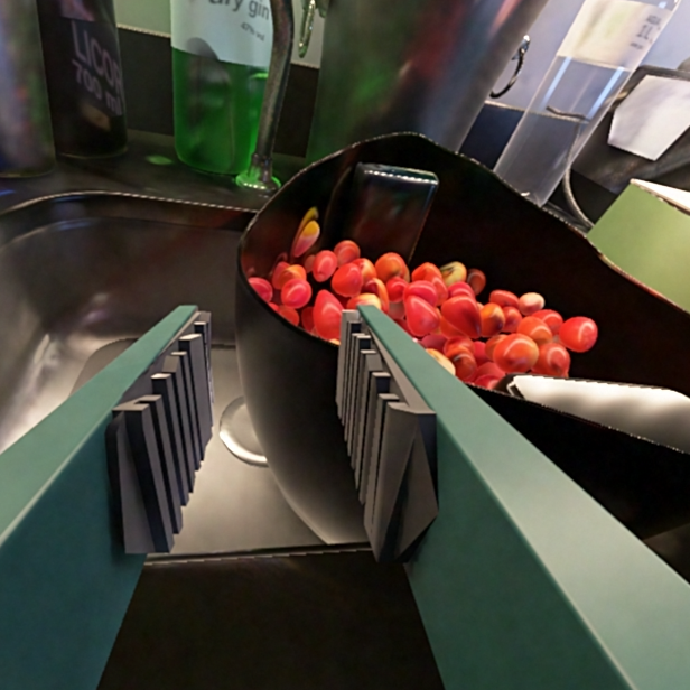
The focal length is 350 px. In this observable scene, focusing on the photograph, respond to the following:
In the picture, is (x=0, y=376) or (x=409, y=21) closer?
(x=0, y=376)

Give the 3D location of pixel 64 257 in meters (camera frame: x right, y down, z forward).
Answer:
(-0.261, -0.080, 0.277)

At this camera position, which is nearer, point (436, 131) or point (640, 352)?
point (640, 352)

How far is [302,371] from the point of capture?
0.454 ft

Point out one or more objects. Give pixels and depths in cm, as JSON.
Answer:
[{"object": "metal ice bucket", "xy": [406, 17], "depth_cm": 30.3}, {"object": "clear water bottle", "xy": [540, 143], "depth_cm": 51.7}, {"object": "tap", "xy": [253, 180], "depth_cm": 37.0}]

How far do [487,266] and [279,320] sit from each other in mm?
265

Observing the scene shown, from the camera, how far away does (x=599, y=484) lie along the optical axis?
109 mm

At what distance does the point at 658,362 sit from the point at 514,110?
442mm

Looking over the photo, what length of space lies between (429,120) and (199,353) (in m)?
0.373

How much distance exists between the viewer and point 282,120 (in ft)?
1.546

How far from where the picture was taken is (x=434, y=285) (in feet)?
0.954

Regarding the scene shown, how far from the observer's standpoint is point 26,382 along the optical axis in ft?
0.805

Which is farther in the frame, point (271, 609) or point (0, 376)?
point (0, 376)

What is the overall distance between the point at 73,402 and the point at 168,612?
0.331 ft

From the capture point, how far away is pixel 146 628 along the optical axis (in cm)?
9.1

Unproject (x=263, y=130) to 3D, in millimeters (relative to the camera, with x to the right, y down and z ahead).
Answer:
(-89, -209, 345)

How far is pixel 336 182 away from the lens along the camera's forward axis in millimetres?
299

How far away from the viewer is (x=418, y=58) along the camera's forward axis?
1.052 ft
